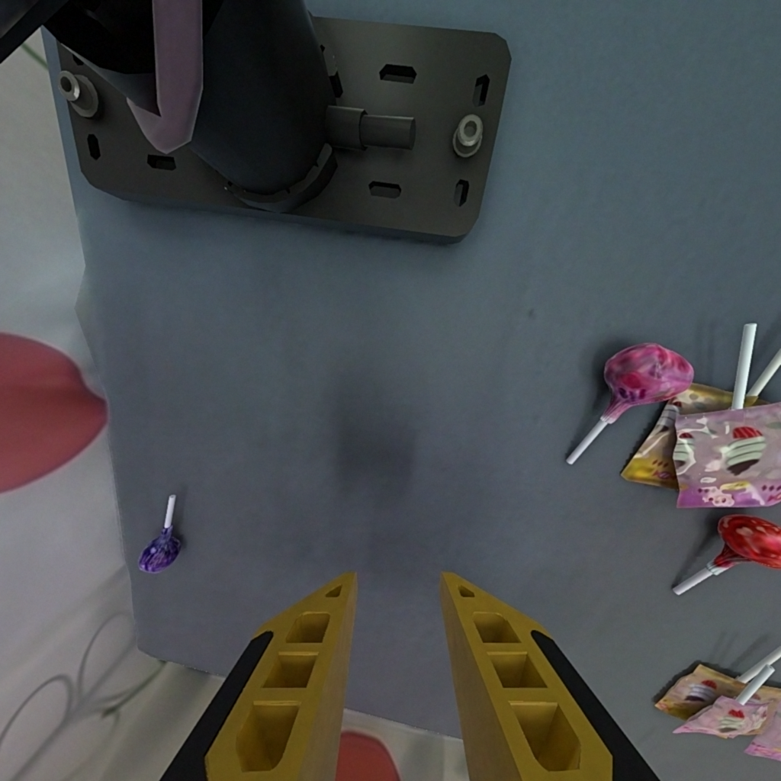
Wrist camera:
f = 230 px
Work out whether, in its camera frame, the gripper shifts up or down to point straight at the pink round lollipop at (644, 380).
Answer: Nudge it up.
Estimate depth: the pink wrapped flat lollipop at (720, 452).
Answer: Approximately 12.2 cm.
Lateral offset direction of the purple round lollipop at (159, 554) relative to the TCP: left or right?
Answer: Should be left.
Looking at the gripper, is the pink wrapped flat lollipop at (720, 452) off to its left or its right?
Answer: Right, that's it.
Give me the in-plane correction for aiming the gripper at the spot at pixel (668, 96).
Answer: 12.0 cm right and 20.5 cm up, roughly.
How far is the spot at pixel (554, 512) laterally from where the fingertips are?
Answer: 11.3 cm right, roughly.
Is the gap between the fingertips and the spot at pixel (618, 37) smaller than 61 cm?
Answer: yes
Should the hand be moved left or right to match up with the pink round lollipop at (644, 380)?
Answer: Confirmed: right.
